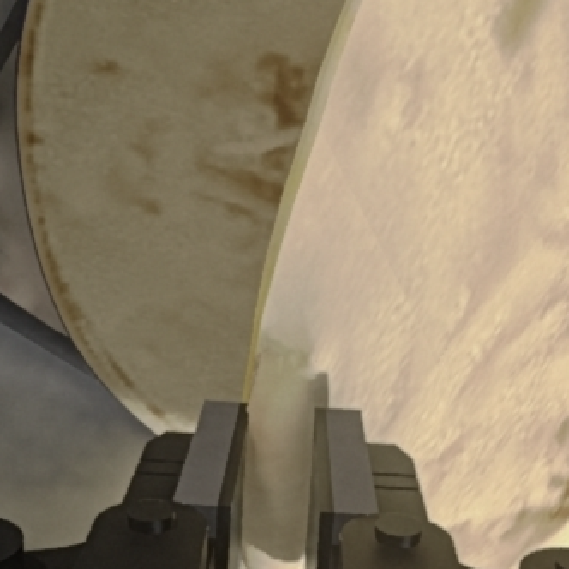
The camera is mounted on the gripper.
### dist point (487, 396) to point (144, 177)? Use cm. No need to be exact. Answer in JSON.
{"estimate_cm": 16}

### dist point (139, 304) to point (465, 448)? Use cm. No need to be exact. Answer in JSON.
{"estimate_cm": 16}

### dist point (59, 501) to point (7, 113)? Use cm. No need to be exact. Answer in JSON.
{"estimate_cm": 13}

### Which is nearest the camera out of point (144, 177) and point (465, 448)? Answer in JSON.
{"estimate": "point (465, 448)"}

### Is point (7, 113) at a shallower depth than point (511, 197)? Answer in JSON.
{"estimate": false}

### In this image, which is closer: point (59, 501) or point (487, 396)? Answer in JSON.
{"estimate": "point (487, 396)"}

